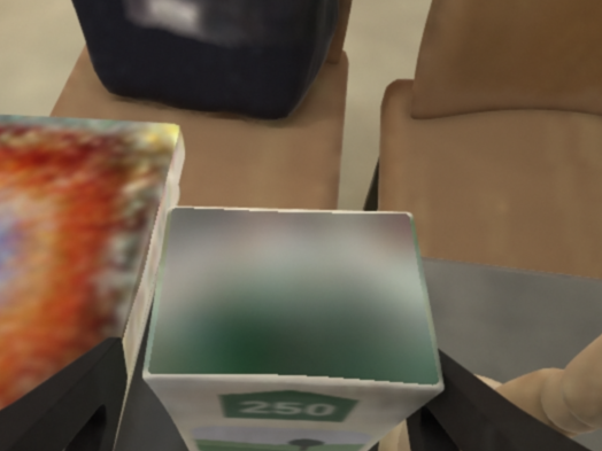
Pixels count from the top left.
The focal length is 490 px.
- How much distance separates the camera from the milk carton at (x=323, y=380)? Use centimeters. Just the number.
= 8.5
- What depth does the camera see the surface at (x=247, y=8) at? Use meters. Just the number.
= 0.567
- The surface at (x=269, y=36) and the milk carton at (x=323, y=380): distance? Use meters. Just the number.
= 0.564
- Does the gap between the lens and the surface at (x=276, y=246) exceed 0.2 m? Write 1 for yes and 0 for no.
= 0
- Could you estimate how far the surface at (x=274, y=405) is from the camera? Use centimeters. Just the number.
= 10.0
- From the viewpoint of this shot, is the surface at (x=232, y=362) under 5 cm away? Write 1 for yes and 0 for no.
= 0
